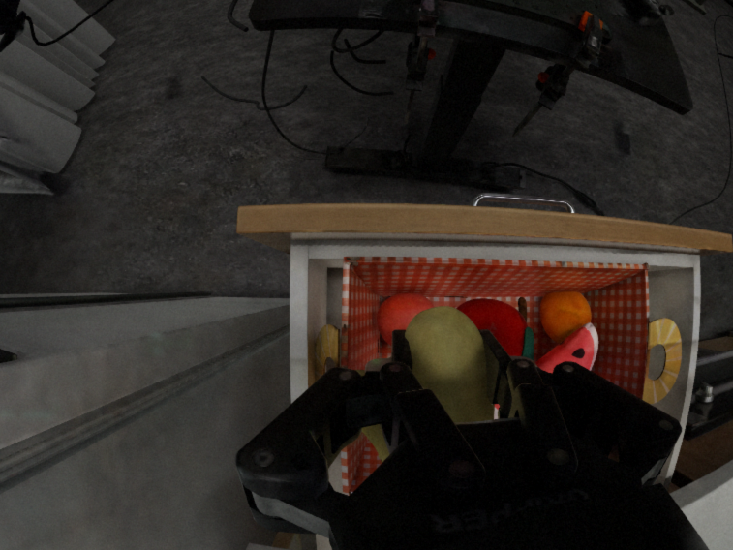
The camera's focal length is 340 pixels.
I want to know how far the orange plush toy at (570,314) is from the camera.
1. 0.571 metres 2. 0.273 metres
2
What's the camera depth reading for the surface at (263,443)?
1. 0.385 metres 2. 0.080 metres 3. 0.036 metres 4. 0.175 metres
2
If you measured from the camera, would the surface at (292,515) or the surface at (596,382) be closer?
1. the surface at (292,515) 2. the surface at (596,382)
1
